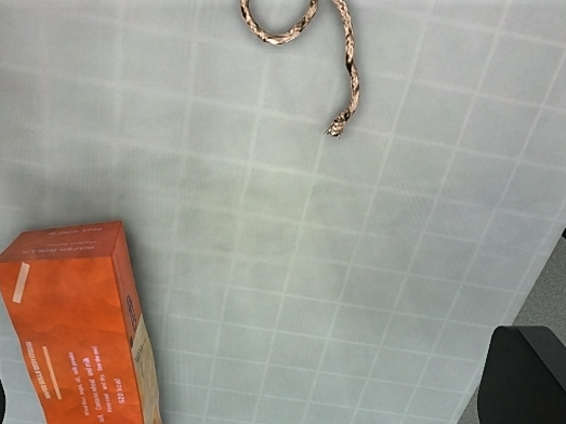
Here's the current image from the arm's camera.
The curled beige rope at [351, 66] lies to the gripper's right.
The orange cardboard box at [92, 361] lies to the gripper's left.
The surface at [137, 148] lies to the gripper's left.
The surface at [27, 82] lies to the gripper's left.
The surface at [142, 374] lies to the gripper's left.
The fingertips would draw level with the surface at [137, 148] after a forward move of 26.2 centimeters.
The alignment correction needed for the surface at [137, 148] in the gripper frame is 8.8 centimeters left and 3.6 centimeters down.
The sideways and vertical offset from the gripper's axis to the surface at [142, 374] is 9.9 centimeters left and 21.7 centimeters down.
